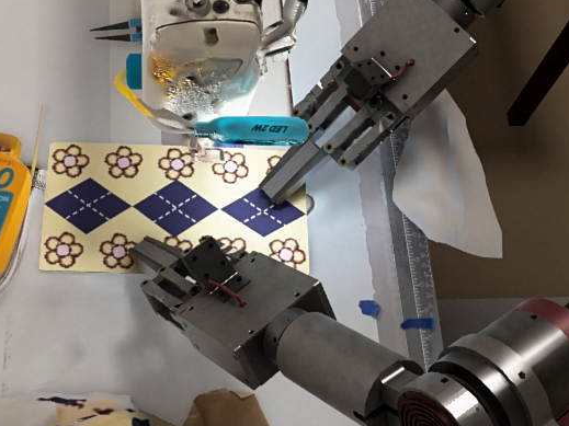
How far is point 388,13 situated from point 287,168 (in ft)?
0.512

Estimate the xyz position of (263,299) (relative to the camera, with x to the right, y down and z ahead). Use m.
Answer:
(-0.015, 0.061, 0.642)

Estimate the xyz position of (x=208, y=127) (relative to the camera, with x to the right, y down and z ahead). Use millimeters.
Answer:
(-59, -67, 713)

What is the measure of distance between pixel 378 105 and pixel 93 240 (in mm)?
276

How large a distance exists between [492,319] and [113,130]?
0.931m

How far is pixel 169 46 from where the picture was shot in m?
0.663

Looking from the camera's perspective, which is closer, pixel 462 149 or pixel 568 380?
pixel 568 380

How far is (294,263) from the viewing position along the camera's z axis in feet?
2.664

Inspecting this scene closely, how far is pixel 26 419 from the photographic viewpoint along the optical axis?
69.8 centimetres

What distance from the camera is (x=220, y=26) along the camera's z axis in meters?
0.656

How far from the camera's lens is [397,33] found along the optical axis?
79.1 cm

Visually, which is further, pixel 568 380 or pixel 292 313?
pixel 292 313

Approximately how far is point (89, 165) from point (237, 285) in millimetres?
244

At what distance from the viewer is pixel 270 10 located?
0.940 metres

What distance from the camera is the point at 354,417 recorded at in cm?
54.8

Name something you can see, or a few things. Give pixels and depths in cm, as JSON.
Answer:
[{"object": "teal lamp", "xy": [277, 130], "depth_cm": 71.4}]

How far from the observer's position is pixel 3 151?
805mm

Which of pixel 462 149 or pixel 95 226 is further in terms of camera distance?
pixel 462 149
